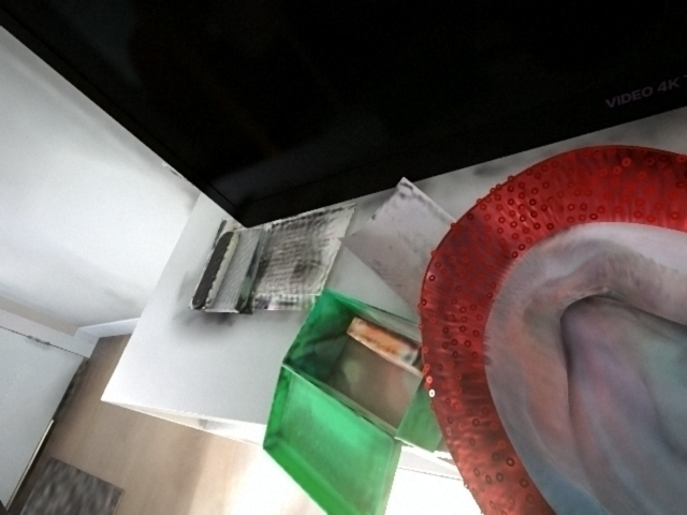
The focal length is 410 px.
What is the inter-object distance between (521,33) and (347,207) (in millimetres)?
296

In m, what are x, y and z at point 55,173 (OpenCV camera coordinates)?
(-0.687, -0.201, 0.977)

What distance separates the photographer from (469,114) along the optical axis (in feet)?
1.152

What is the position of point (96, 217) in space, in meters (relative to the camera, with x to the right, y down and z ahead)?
(-0.680, -0.111, 1.126)

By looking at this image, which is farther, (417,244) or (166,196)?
(166,196)

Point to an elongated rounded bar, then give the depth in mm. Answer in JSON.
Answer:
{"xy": [221, 250], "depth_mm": 629}

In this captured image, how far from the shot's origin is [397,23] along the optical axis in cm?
30.1

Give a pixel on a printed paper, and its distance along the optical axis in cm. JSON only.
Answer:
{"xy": [316, 236], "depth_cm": 54.8}

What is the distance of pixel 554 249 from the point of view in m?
0.257

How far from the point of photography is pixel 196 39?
35.0cm

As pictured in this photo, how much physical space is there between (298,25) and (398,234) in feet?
0.710

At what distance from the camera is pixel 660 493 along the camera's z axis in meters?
0.232

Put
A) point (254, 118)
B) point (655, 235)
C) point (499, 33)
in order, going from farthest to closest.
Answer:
point (254, 118)
point (499, 33)
point (655, 235)

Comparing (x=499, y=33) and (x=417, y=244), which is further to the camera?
(x=417, y=244)

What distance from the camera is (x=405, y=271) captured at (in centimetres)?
41.3

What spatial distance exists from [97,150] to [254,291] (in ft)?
1.894

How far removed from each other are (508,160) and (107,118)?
0.735 m

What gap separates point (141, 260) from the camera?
131.7cm

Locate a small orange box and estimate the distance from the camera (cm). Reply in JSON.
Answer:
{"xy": [393, 351], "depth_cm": 30.6}

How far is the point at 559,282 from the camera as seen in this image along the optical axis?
0.887 ft
